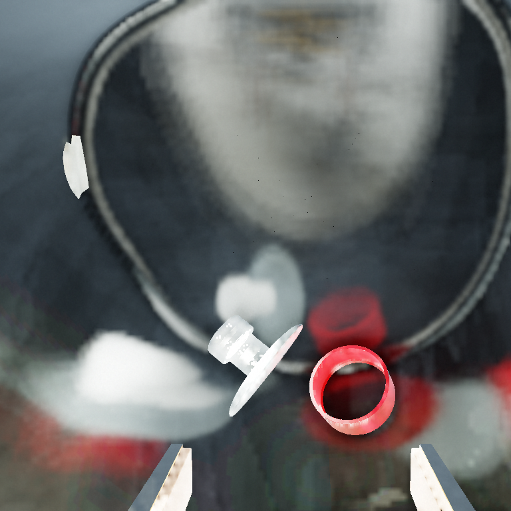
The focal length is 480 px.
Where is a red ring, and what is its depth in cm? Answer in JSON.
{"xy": [321, 380], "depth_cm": 33.0}
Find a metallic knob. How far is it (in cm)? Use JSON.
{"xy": [231, 337], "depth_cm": 28.8}
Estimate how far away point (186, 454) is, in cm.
14.9
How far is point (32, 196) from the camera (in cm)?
20.7
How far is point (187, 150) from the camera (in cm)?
24.0
